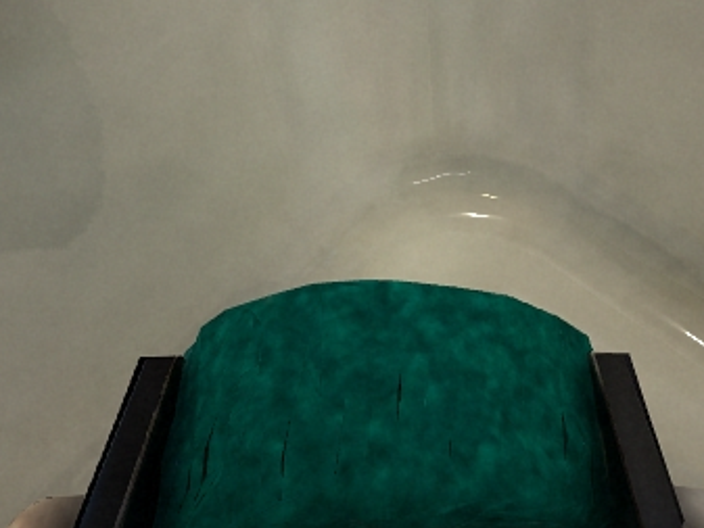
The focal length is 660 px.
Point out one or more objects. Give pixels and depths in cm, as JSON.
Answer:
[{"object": "green scrubber", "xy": [433, 451], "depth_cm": 9.2}]

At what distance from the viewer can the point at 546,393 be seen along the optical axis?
10.4 cm

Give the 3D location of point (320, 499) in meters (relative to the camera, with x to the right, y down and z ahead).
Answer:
(-0.004, 0.032, 0.091)

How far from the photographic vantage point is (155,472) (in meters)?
0.11

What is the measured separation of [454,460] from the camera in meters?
0.09

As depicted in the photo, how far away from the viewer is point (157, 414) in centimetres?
11.4

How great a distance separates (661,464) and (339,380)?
53mm

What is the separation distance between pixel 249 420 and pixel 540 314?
52 mm

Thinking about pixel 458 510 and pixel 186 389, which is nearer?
pixel 458 510

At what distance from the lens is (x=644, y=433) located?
0.10m

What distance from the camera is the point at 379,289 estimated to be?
0.11m

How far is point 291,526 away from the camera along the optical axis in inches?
3.64

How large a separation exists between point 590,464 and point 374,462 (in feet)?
0.13

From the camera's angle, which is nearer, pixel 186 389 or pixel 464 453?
pixel 464 453

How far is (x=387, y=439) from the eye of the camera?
0.09 meters

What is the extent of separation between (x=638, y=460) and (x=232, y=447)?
0.06 metres

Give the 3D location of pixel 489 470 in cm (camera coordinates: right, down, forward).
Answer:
(2.0, 3.0, 9.3)
